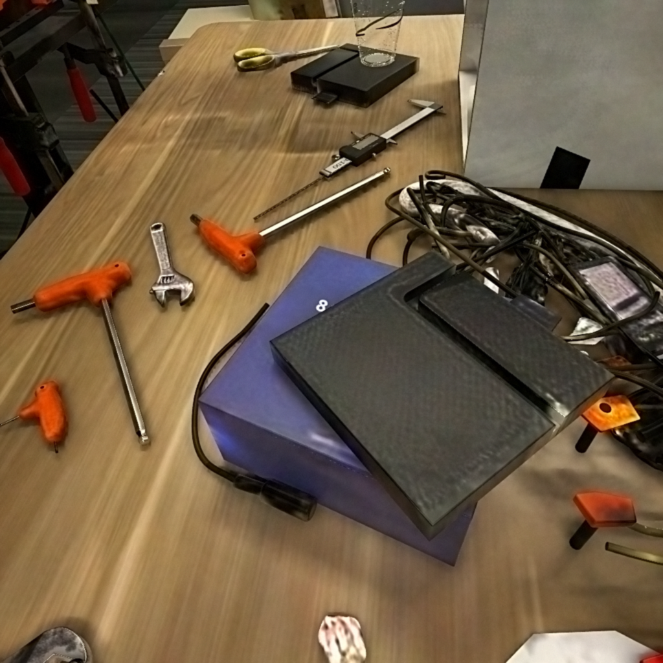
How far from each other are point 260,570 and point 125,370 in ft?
0.693

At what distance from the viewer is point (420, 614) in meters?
0.310

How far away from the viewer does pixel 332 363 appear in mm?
314

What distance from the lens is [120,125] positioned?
0.781m

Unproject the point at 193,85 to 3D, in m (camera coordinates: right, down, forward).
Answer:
(-0.236, -0.420, 0.865)

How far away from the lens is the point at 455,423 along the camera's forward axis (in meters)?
0.280

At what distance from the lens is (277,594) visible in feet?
1.058

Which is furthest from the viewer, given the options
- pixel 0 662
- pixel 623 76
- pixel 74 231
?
pixel 74 231

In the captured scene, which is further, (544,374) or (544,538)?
(544,538)

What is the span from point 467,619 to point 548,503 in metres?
0.098

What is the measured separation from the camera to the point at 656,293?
0.427 meters

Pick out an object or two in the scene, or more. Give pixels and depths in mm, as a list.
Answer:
- black slab (422, 427): 280 mm
- black cable (284, 499): 346 mm
- small crumpled wrapper (332, 640): 296 mm

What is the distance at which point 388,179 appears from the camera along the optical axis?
0.630 meters

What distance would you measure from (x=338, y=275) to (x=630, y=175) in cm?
39.3

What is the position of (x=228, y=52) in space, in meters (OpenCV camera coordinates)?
(-0.193, -0.526, 0.956)

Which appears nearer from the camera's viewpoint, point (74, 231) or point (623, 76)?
point (623, 76)

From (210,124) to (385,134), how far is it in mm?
269

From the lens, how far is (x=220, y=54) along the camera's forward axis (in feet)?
3.125
